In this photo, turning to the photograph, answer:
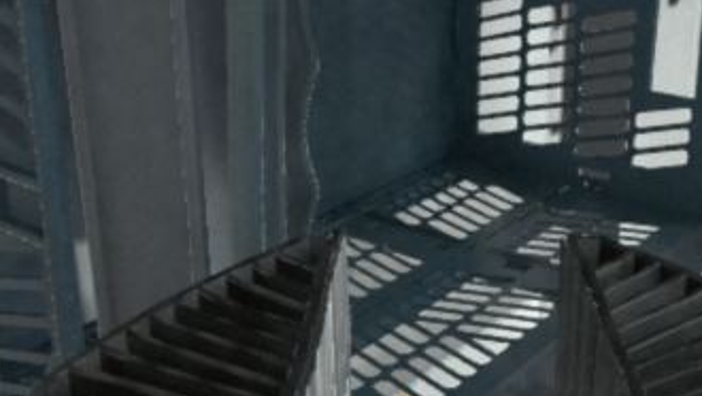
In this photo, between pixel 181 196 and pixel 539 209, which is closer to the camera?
pixel 181 196

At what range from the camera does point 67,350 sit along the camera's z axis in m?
0.22

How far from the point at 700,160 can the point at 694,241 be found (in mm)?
38

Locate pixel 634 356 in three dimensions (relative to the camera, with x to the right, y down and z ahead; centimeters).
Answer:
(2.9, 1.6, 10.8)

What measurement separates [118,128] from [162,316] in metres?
0.07

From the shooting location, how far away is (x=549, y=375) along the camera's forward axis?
1.056 ft

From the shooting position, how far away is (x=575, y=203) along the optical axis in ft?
1.49

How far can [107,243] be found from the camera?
19.7cm

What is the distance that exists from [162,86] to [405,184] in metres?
0.31

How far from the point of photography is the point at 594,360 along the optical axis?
115mm

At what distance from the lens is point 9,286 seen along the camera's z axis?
23.7 cm

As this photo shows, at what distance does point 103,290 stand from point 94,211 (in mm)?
16

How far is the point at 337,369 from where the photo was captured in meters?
0.13

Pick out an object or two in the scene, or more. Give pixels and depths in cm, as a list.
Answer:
- grey blue plastic crate (247, 41): 15.6 cm

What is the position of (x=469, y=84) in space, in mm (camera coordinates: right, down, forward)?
(54, -52, 491)

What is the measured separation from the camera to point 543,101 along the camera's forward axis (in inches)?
23.02
